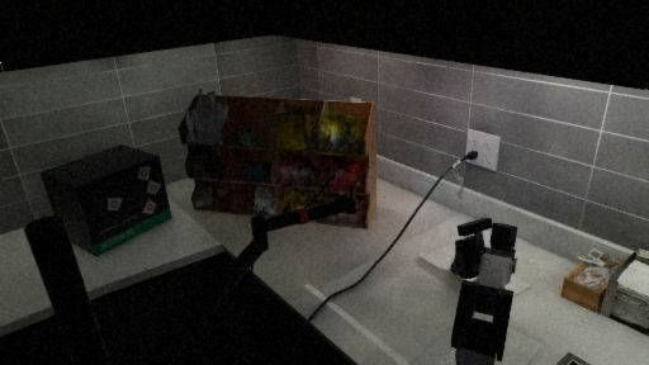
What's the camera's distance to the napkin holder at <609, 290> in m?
1.13
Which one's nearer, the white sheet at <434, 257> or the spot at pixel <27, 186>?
white sheet at <434, 257>
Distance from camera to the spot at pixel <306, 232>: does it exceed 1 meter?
Yes.
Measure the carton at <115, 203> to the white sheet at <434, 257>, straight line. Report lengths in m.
1.04
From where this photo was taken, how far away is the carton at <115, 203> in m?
1.52
